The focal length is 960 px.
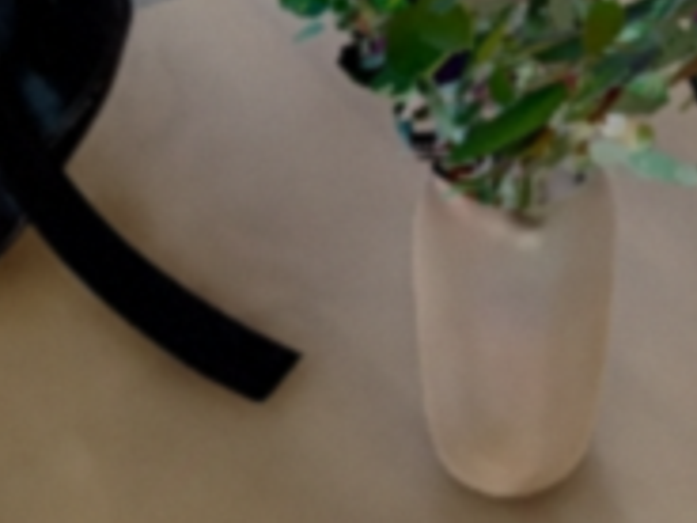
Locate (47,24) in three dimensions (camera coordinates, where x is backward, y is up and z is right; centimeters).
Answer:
(-42.5, 9.9, -12.1)

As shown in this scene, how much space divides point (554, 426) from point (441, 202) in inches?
3.24

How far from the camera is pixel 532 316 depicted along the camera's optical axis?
0.827ft

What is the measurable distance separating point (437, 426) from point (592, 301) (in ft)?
0.244

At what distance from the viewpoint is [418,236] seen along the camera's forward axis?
0.864ft

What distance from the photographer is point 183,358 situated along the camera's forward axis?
0.381 metres

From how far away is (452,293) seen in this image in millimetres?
257

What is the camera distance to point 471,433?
0.961ft

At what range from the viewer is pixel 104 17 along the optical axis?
0.447 metres

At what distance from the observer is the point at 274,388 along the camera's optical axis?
366mm

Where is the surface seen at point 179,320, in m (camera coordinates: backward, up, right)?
(-0.390, -0.021, -0.060)

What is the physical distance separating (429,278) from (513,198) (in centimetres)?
3.2

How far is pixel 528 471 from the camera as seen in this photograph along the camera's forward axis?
300mm

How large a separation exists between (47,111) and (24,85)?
1.3 centimetres

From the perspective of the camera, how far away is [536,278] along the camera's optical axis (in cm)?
24.4

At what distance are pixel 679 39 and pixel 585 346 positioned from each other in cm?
13.4

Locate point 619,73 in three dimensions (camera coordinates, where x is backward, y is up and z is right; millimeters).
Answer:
(-98, 20, 28)
